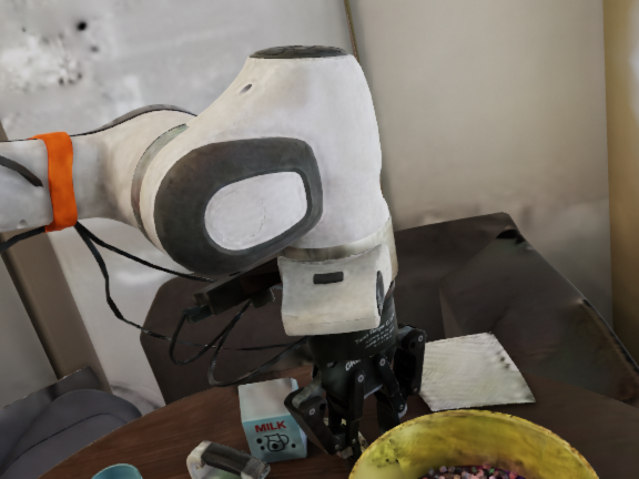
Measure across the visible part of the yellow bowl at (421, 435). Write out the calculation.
True span ≈ 4.5 cm
Edges: (473, 410), (473, 465)
Span in pixels = 465 − 410 = 55 px
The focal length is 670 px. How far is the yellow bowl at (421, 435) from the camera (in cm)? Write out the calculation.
Distance = focal length × true span / span in pixels = 670 × 4.5 / 55 = 54.8 cm
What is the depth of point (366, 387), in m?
0.55
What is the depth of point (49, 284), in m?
2.02
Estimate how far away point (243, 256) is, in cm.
41.4
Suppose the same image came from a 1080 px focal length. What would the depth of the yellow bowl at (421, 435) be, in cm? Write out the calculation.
Distance = focal length × true span / span in pixels = 1080 × 4.5 / 55 = 88.4 cm
